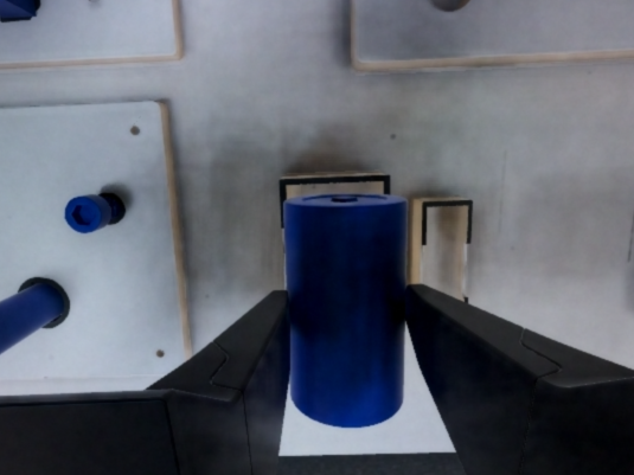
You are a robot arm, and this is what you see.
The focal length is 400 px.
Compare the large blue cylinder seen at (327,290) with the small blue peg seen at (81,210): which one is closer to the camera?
large blue cylinder
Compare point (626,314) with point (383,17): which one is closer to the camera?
point (383,17)
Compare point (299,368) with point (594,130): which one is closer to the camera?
point (299,368)
